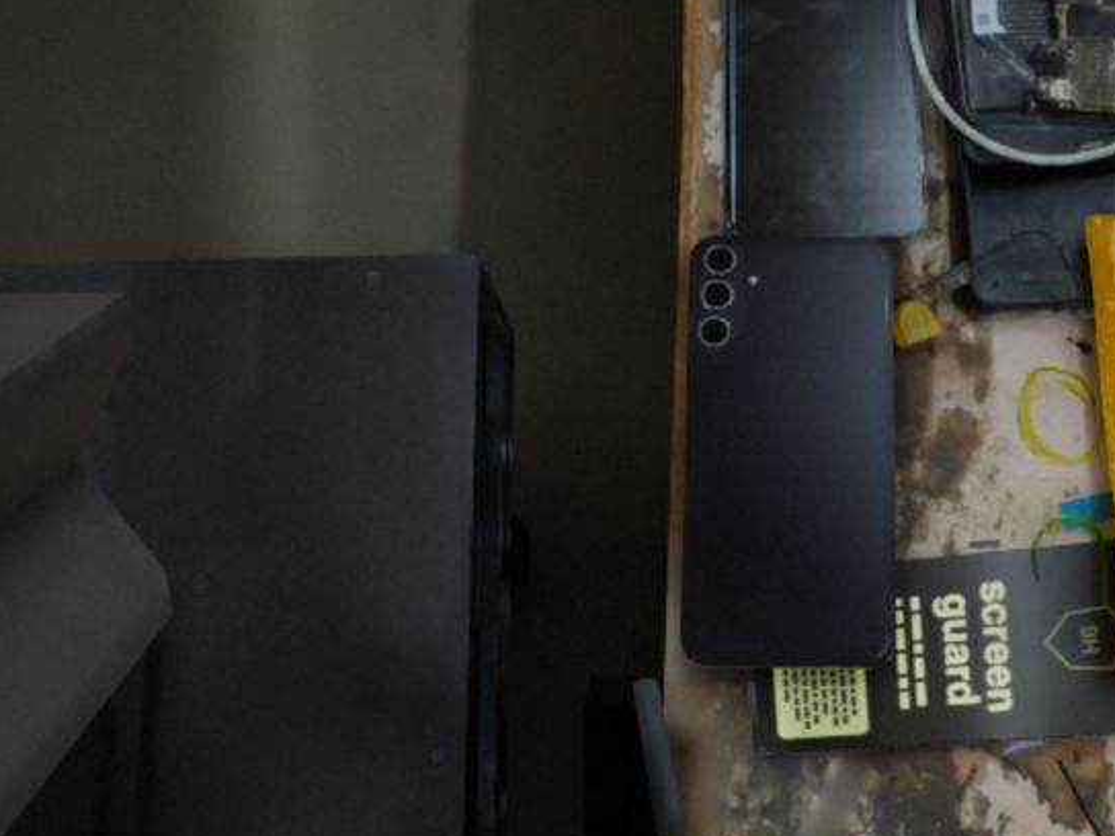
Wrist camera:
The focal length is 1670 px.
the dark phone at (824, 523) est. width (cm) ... 7
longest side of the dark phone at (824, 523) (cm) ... 16
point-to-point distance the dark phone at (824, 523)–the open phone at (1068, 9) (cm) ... 21
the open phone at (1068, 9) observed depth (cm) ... 62
